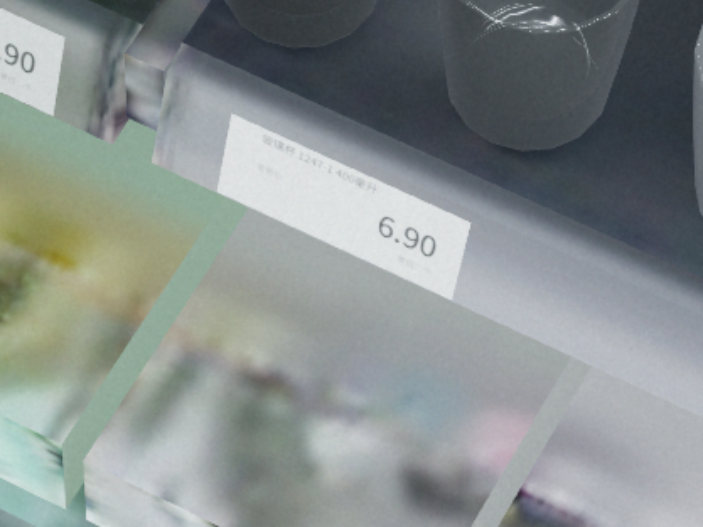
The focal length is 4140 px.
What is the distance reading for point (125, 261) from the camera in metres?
1.760

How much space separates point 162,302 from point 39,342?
0.190ft

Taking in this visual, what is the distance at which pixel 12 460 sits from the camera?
174.7cm

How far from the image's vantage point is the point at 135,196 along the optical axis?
1778 mm

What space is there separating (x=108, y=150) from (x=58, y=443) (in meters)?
0.147

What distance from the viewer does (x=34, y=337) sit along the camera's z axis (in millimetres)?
1739

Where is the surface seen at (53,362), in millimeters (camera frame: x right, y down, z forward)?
(-125, 42, 1733)

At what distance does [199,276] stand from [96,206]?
57 mm

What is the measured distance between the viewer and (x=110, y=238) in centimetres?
176.7

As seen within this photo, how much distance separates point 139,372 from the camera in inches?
69.81

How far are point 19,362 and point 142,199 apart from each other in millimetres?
96

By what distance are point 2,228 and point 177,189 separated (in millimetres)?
77

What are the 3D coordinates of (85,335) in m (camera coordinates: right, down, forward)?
(-0.112, 0.030, 1.740)

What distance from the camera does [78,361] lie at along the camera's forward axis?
1.734 metres

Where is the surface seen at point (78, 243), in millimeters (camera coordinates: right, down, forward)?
(-116, -9, 1765)

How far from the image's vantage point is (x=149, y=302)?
175.0 centimetres

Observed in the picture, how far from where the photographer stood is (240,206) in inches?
71.18

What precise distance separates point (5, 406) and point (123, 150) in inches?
5.38
